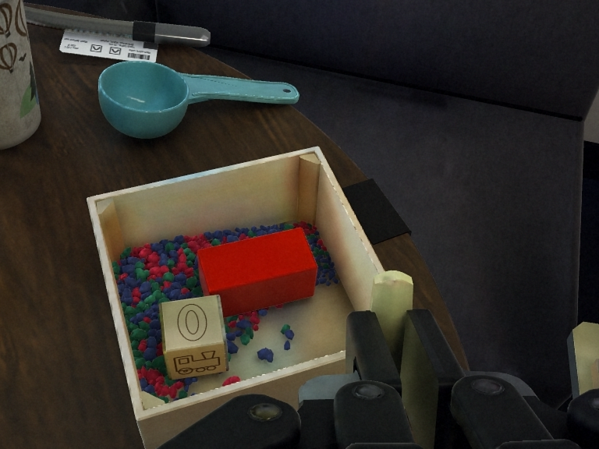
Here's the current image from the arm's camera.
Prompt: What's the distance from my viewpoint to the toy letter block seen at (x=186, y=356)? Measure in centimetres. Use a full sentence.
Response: The camera is separated from the toy letter block seen at (x=186, y=356) by 35.1 centimeters.

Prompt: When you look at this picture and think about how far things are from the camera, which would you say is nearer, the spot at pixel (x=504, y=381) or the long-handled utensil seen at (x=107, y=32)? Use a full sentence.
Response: Of the spot at pixel (x=504, y=381) and the long-handled utensil seen at (x=107, y=32), the shallower in depth is the spot at pixel (x=504, y=381).

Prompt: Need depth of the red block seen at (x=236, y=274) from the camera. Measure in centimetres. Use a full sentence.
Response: The red block seen at (x=236, y=274) lies at roughly 37.4 centimeters from the camera.

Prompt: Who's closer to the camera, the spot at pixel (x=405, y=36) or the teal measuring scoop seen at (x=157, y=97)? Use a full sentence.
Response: Of the spot at pixel (x=405, y=36) and the teal measuring scoop seen at (x=157, y=97), the lower depth value goes to the teal measuring scoop seen at (x=157, y=97).

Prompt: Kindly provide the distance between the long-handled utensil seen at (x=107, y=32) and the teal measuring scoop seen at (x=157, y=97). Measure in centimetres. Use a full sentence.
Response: The straight-line distance between the long-handled utensil seen at (x=107, y=32) and the teal measuring scoop seen at (x=157, y=97) is 8.3 centimeters.

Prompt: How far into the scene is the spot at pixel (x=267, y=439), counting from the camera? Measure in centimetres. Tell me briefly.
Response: The spot at pixel (x=267, y=439) sits 11.2 centimeters from the camera.

